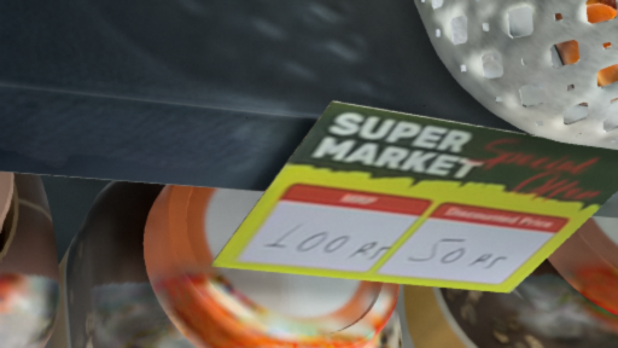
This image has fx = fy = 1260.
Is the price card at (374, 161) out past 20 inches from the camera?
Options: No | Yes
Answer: No
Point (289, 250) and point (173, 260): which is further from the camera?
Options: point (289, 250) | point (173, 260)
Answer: point (173, 260)
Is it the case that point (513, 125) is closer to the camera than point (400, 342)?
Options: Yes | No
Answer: Yes
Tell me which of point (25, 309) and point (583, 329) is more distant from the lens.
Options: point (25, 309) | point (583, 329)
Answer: point (583, 329)
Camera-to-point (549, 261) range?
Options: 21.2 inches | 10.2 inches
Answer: 21.2 inches
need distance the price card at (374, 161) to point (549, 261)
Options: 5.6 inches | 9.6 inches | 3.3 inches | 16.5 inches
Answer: 9.6 inches
